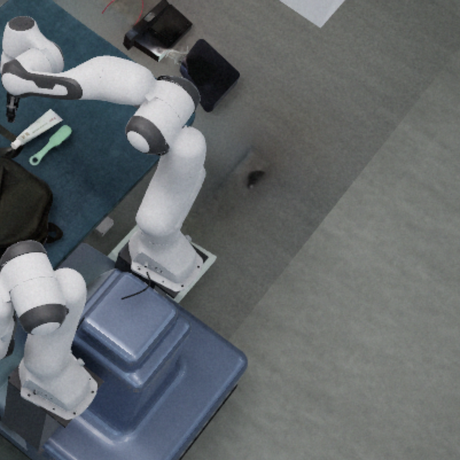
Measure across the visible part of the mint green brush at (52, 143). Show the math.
True size: about 16.6 cm
Edges: (32, 165), (69, 127)
Size in pixels = sqrt((69 - 32)^2 + (165 - 127)^2) = 53 px
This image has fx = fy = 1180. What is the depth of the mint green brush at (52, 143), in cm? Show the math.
Depth = focal length * true size / size in pixels = 1180 * 16.6 / 53 = 369.6 cm
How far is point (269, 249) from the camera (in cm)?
433.2
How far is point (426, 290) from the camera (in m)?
4.320
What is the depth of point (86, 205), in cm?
349.6
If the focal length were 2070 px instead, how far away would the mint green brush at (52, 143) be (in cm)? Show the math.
Depth = focal length * true size / size in pixels = 2070 * 16.6 / 53 = 648.3 cm
